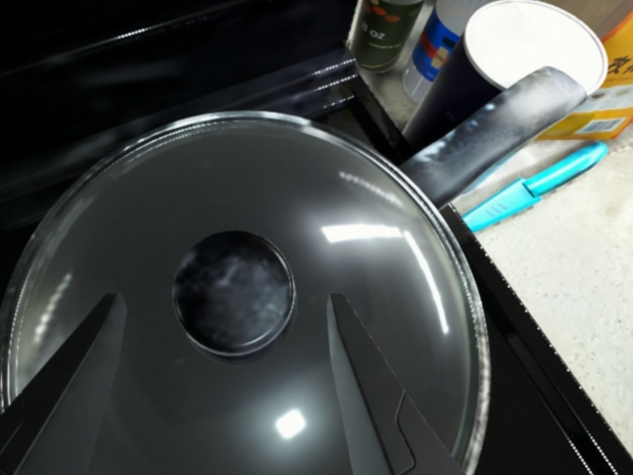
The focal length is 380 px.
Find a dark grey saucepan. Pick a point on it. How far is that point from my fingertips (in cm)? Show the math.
Where the fingertips would meet: at (225, 301), depth ≈ 12.4 cm
Dark grey saucepan: at (537, 96), depth ≈ 19.0 cm
Forward = object depth − fingertip depth = 19.0 − 12.4 = 6.6 cm
Right of the fingertips ≈ 14.9 cm
Down from the fingertips ≈ -8.2 cm
Straight-line distance = √(forward² + right² + down²) = √(6.6² + 14.9² + (-8.2)²) = 18.2 cm
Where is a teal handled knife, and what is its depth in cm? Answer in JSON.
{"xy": [507, 198], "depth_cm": 33.3}
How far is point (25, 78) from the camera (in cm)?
22.7
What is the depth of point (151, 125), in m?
0.295
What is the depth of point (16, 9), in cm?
17.9
